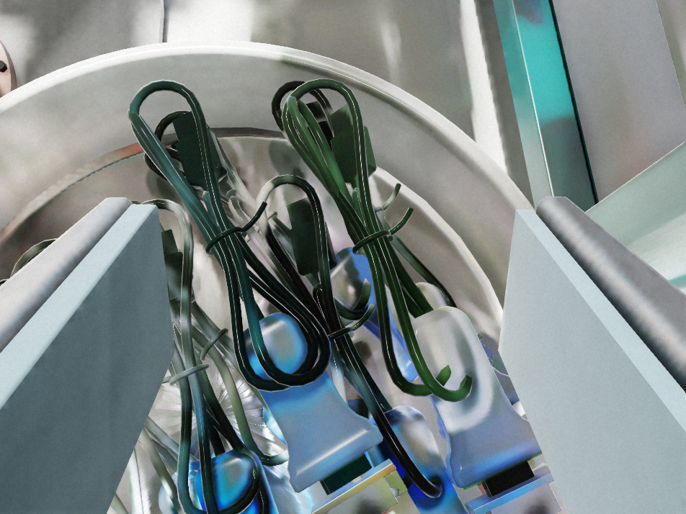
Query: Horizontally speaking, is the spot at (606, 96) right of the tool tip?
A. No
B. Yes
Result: B
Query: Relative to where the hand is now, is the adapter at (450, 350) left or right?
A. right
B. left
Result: A
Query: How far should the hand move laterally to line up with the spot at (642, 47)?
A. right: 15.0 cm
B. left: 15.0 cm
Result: A
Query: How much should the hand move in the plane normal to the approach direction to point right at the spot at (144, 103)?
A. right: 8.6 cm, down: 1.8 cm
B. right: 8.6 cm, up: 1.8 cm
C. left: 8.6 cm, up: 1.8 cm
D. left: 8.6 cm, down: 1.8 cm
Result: D
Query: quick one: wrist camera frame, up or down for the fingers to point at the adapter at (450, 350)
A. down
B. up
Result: A
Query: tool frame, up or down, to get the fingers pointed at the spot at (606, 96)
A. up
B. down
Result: B
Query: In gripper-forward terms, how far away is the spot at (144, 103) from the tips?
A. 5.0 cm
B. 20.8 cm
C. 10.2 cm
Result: B
